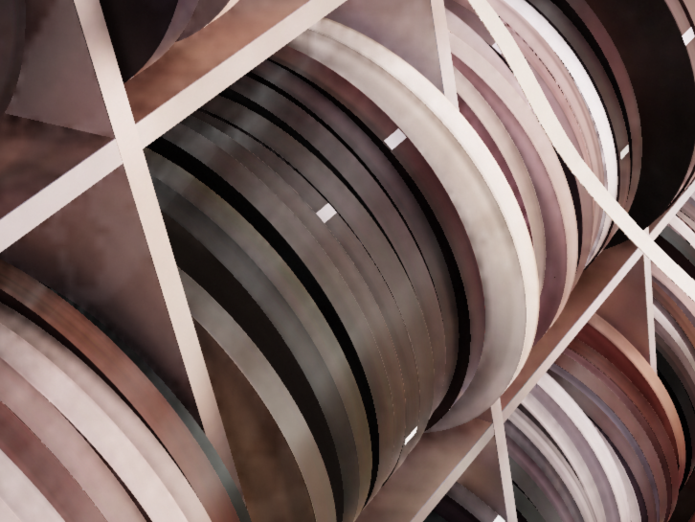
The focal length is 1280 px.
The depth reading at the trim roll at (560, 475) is 148.4 cm.
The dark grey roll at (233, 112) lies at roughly 102.1 cm from the camera.
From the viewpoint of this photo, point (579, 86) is 120.5 cm away.
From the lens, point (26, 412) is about 80.5 cm away.
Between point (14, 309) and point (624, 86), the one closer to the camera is point (14, 309).
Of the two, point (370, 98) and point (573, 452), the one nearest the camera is point (370, 98).
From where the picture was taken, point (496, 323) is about 111.9 cm away.
